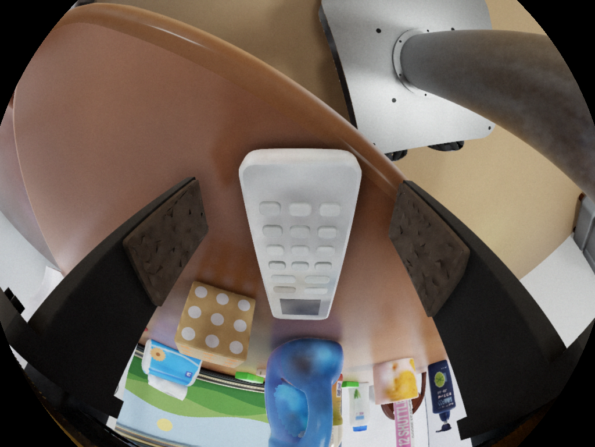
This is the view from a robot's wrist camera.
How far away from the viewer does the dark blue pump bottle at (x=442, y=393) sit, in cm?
The dark blue pump bottle at (x=442, y=393) sits 39.7 centimetres from the camera.
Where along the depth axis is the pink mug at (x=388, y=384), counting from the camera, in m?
The pink mug at (x=388, y=384) lies at roughly 0.323 metres from the camera.
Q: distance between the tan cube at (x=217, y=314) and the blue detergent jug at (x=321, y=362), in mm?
The distance separating the tan cube at (x=217, y=314) and the blue detergent jug at (x=321, y=362) is roughly 140 millimetres.
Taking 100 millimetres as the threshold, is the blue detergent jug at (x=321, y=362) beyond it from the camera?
Yes
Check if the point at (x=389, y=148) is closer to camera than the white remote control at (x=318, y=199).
No
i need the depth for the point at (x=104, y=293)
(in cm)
Seen from the camera, the point at (x=104, y=293) lies at a depth of 3.4 centimetres.
